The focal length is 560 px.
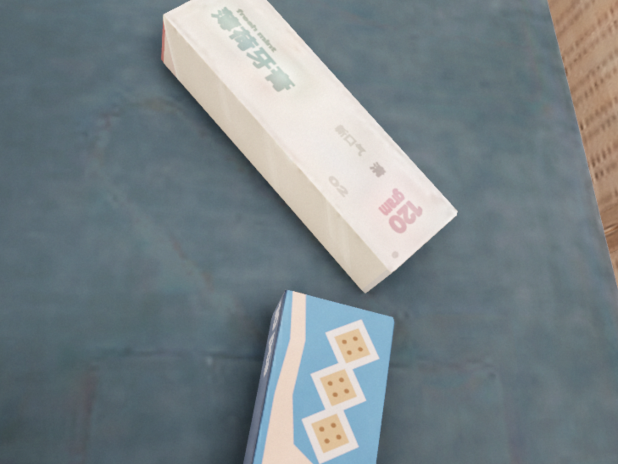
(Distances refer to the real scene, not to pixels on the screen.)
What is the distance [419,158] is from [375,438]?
18.9 centimetres

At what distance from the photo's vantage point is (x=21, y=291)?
27.5 cm

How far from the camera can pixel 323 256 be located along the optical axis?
32.5cm

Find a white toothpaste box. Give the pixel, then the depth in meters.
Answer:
[302, 145], 0.301 meters

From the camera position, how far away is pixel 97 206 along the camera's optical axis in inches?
11.86

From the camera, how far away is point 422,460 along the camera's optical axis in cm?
29.5

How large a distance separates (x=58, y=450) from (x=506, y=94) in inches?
14.27

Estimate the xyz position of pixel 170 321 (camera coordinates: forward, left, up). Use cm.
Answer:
(28.9, 7.2, -4.6)

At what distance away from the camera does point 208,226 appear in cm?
31.3

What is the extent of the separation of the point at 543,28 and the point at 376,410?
345 millimetres

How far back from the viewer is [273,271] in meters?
0.313

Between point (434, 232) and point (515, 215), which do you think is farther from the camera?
point (515, 215)

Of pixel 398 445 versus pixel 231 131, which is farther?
pixel 231 131

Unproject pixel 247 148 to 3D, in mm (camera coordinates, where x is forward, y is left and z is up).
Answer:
(326, 36, 48)

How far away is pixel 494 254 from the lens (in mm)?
356

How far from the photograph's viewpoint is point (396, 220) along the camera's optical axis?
298mm

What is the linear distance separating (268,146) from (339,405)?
0.462 ft

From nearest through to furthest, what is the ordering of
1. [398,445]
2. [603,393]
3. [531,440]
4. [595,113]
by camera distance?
[398,445] < [531,440] < [603,393] < [595,113]
